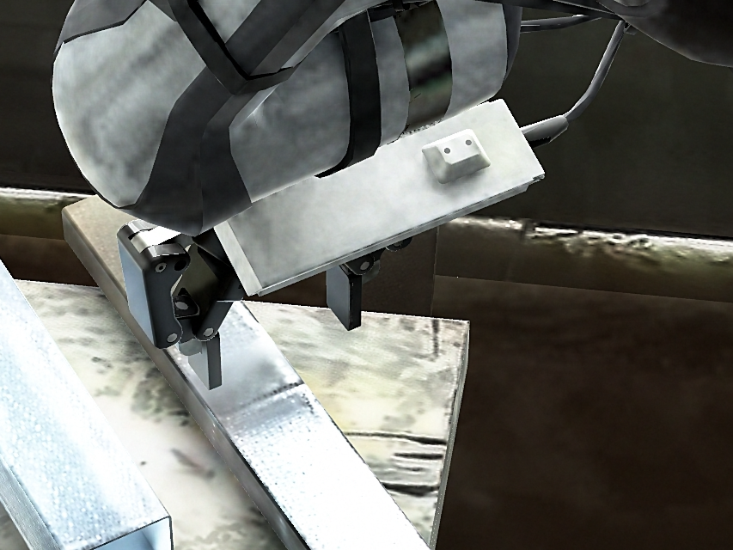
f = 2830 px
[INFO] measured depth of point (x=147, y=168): 101.0 centimeters
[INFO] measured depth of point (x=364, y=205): 114.7 centimeters
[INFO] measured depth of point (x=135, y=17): 98.1 centimeters
